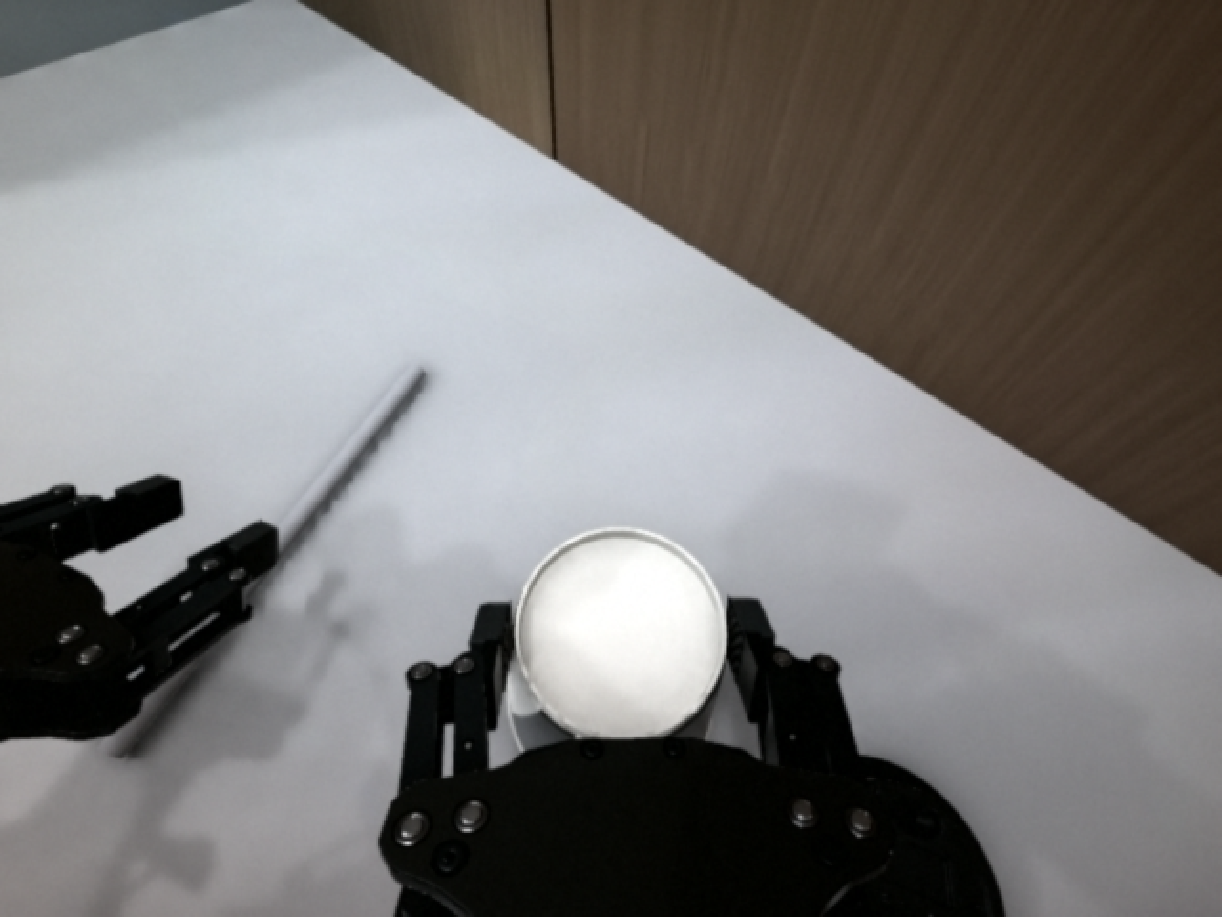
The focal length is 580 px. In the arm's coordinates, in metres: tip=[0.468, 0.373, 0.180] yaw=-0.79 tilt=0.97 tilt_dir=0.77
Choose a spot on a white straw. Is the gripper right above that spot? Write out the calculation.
White straw: at (358, 438)
Going straight down, the gripper lands at: (608, 676)
Offset right in the image ~ -0.124 m
Offset up in the image ~ 0.114 m
Image right, in the arm's axes = (cos(yaw), sin(yaw)) = (cos(-0.79), sin(-0.79)) = (0.704, -0.710)
Image up, in the arm's axes = (-sin(yaw), cos(yaw)) = (0.710, 0.704)
Move = offset right * image right + offset up * image up = -0.124 * (0.704, -0.710) + 0.114 * (0.710, 0.704) = (-0.006, 0.168) m
New position = tip + move = (0.468, 0.373) + (-0.006, 0.168) = (0.462, 0.541) m
Distance to move = sqrt((-0.006)**2 + 0.168**2) = 0.168 m
Lined up (within 0.02 m)? 0.168 >= 0.02, so no
